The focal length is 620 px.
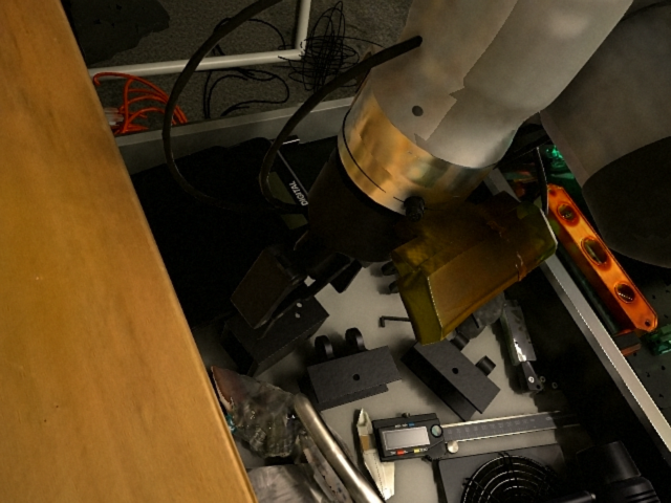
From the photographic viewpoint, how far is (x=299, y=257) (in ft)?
1.29

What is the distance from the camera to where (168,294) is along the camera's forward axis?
0.38 meters

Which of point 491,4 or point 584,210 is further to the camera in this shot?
point 584,210

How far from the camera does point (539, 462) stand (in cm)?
54.6

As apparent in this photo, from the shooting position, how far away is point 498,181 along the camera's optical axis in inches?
23.95

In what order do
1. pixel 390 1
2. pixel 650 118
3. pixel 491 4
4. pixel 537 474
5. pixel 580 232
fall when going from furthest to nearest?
pixel 390 1 > pixel 580 232 > pixel 537 474 > pixel 650 118 > pixel 491 4

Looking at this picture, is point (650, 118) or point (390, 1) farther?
point (390, 1)

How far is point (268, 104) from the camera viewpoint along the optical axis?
68.89 inches

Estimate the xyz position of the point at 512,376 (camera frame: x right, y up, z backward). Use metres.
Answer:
(0.167, -0.118, -0.589)

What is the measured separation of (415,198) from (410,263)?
1.50 inches

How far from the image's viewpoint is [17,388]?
328 millimetres

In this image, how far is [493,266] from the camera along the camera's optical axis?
0.36m

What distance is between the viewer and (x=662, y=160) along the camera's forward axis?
28.1 cm

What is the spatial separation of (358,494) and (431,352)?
0.14 m

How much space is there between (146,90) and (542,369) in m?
1.31

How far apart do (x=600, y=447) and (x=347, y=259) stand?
0.929ft

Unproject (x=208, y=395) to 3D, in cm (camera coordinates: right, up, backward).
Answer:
(-7.2, -8.2, -35.4)
